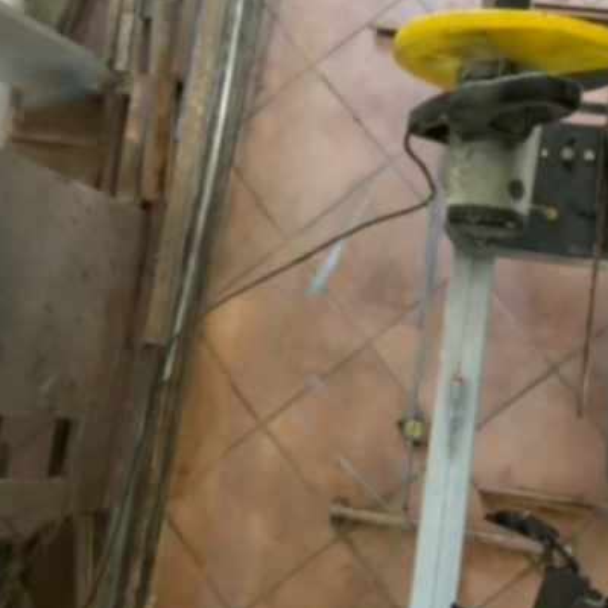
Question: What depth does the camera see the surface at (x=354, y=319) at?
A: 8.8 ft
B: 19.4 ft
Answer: A

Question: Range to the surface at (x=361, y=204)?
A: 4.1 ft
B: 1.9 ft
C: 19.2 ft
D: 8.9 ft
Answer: D

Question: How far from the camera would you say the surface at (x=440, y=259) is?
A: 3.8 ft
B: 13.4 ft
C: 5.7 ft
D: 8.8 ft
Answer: D

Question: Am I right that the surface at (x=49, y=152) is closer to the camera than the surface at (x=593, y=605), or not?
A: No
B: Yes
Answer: A

